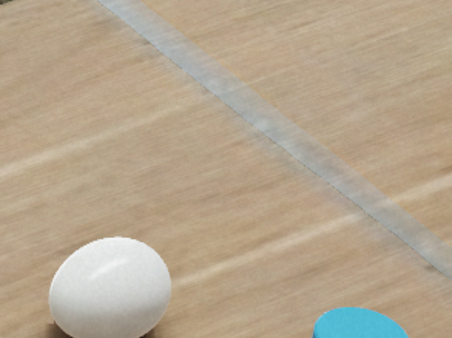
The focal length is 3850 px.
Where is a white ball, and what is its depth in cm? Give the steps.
Pixel: (91, 289)
Edge pixels: (49, 291), (170, 291)
Size in the image = 170 - 49 = 121 px
Physical size ≈ 5.4 cm
Distance from the camera = focal length * physical size / size in the image = 3850 * 5.4 / 121 = 171.8 cm
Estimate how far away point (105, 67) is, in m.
1.892
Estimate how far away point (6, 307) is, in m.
1.719
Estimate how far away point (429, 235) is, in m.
1.818
